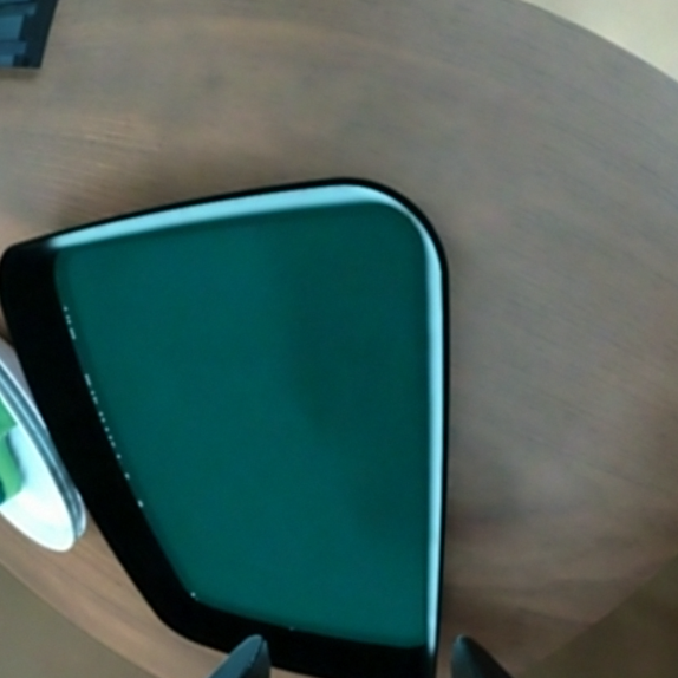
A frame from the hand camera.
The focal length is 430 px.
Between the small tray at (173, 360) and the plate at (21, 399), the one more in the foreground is the small tray.
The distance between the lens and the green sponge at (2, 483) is 240 mm.
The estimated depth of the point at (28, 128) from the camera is 165 mm.
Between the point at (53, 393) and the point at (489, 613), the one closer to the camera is the point at (53, 393).
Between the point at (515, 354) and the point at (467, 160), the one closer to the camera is the point at (467, 160).
